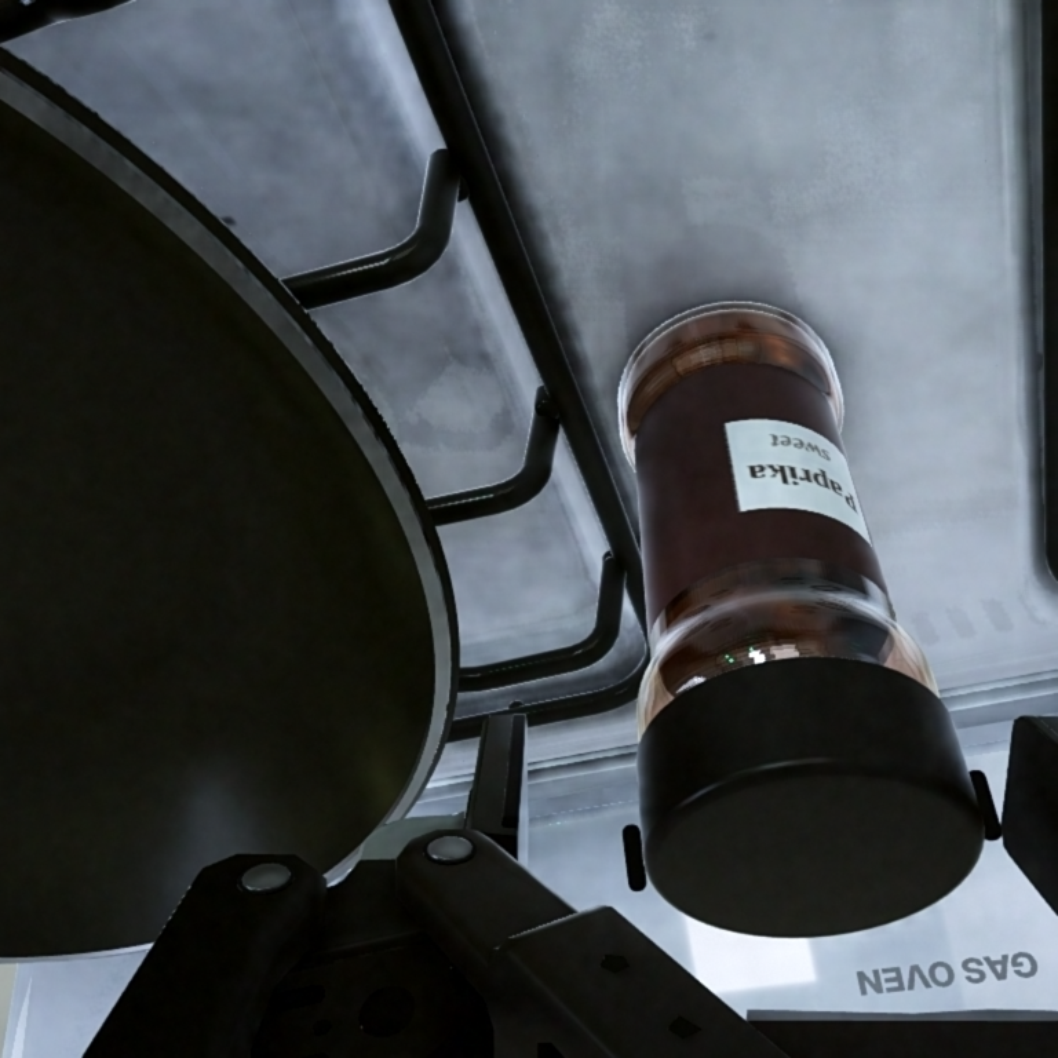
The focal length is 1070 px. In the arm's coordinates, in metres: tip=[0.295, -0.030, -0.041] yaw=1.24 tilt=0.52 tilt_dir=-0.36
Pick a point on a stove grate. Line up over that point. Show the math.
Stove grate: pixel (419, 21)
Going straight down, the gripper lands at: (738, 644)
Gap right in the picture ≈ -0.057 m
Gap up in the picture ≈ 0.078 m
Picture right, in the arm's axes = (cos(yaw), sin(yaw)) = (cos(1.24), sin(1.24)) = (0.325, 0.946)
Picture up, in the arm's axes = (-sin(yaw), cos(yaw)) = (-0.946, 0.325)
Move = gap right · picture right + gap up · picture up = -0.057 · (0.325, 0.946) + 0.078 · (-0.946, 0.325) = (-0.092, -0.029) m
Target = tip + move = (0.295, -0.030) + (-0.092, -0.029) = (0.203, -0.059) m
Length of the move = √((-0.092)² + (-0.029)²) = 0.096 m
Lined up before the move (within 0.02 m)? 0.096 ≥ 0.02, so no
